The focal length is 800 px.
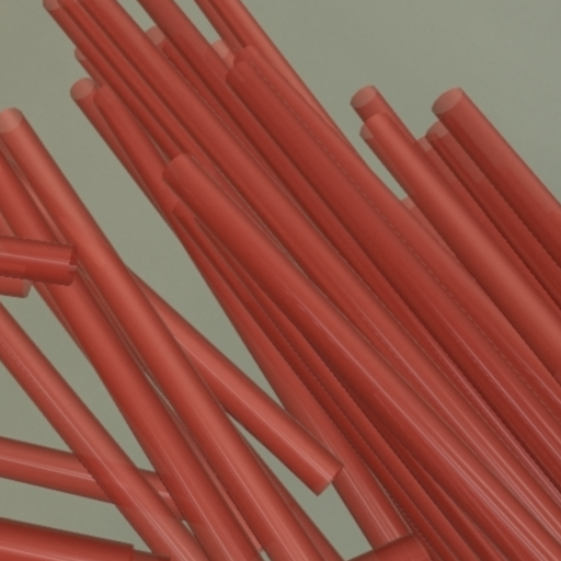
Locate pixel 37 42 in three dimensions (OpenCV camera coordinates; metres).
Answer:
(-0.052, -0.051, 0.164)

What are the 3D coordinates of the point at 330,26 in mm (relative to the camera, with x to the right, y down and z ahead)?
(11, -56, 176)

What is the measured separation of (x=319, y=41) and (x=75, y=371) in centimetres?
9.2

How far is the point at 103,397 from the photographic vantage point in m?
0.12

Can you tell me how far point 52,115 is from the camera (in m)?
0.15

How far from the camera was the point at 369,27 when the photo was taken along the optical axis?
0.582 ft

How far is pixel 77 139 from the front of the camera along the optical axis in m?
0.15

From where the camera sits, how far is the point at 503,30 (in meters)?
0.18

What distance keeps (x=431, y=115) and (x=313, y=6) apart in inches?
1.53

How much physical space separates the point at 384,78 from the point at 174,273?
6.5 cm

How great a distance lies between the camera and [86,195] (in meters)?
0.14

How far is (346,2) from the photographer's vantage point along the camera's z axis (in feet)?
0.59

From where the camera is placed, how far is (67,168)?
147 mm

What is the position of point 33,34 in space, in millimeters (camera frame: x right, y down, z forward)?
(-53, -53, 165)

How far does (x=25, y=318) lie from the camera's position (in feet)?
0.43
